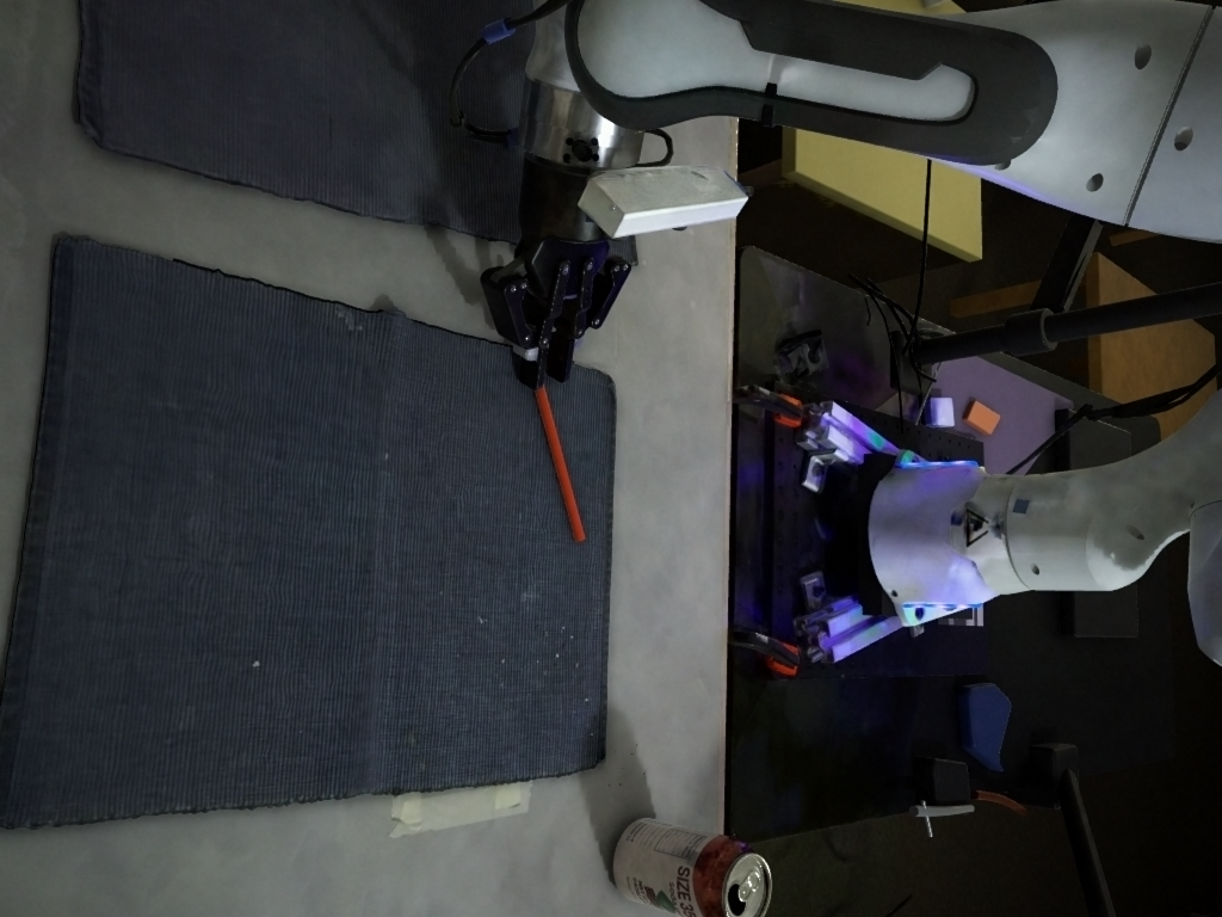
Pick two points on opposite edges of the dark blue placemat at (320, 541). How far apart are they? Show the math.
Real size ≈ 42.6 cm
Opposite edges: (24, 532), (612, 550)
Apparent size = √((612 - 24)² + (550 - 532)²) = 588 px
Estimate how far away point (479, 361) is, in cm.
75.3
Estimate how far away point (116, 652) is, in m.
0.56
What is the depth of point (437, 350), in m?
0.73
